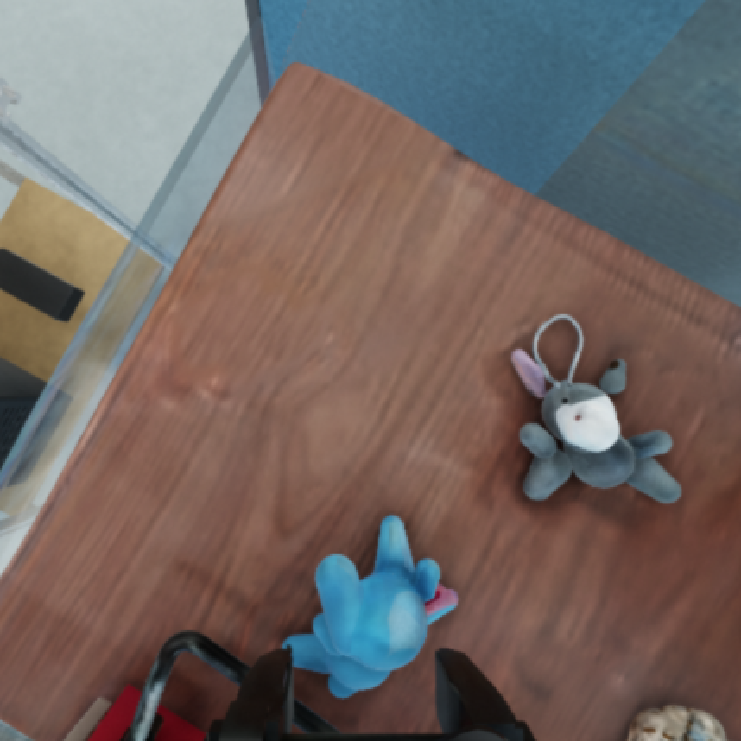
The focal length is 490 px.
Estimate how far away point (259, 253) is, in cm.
26.2
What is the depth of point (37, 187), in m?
0.82
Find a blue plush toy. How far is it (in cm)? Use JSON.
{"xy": [356, 650], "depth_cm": 20.9}
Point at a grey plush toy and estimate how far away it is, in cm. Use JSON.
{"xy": [579, 422], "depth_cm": 21.8}
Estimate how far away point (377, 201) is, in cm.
26.3
